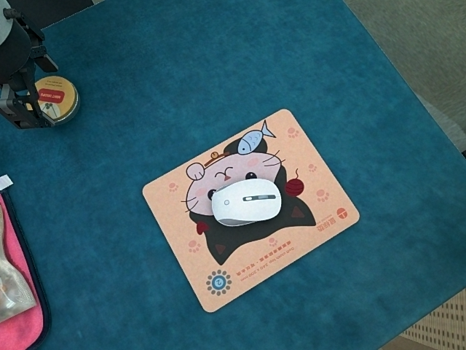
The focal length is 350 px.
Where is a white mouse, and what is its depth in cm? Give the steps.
Location: (266, 199)
Edge pixels: (212, 209), (280, 194)
Apparent span = sqrt((280 - 212)^2 + (209 - 194)^2) = 70 px
Actual span ≈ 9.9 cm
Distance = focal length * actual span / apparent span = 350 * 9.9 / 70 = 49.5 cm
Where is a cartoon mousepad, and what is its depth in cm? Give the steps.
Location: (309, 200)
Edge pixels: (173, 252), (322, 159)
Apparent span = sqrt((322 - 173)^2 + (252 - 159)^2) = 176 px
Actual span ≈ 25.6 cm
Distance = focal length * actual span / apparent span = 350 * 25.6 / 176 = 50.9 cm
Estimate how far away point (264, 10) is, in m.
0.602
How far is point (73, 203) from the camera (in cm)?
51.5
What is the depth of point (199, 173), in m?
0.521
